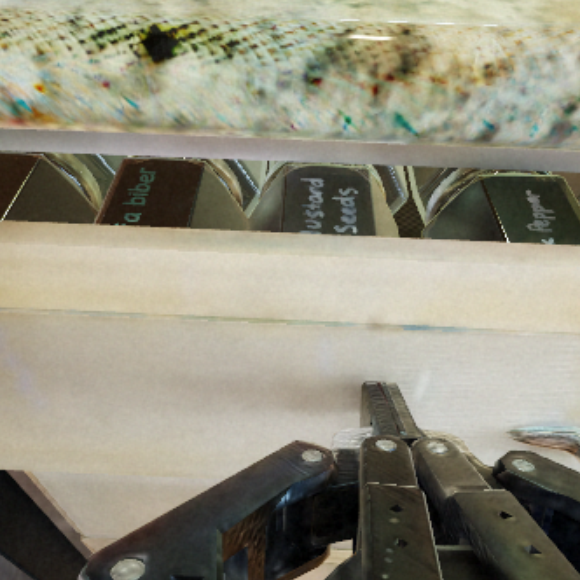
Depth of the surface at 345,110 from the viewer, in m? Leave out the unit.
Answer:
0.151
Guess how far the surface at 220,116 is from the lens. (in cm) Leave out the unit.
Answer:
15.3
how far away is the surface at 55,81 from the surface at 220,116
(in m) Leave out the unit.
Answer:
0.046
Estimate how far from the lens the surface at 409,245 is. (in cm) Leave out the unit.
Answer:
14.3
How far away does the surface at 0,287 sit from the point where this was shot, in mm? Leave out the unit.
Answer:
143
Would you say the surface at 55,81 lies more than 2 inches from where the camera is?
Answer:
yes
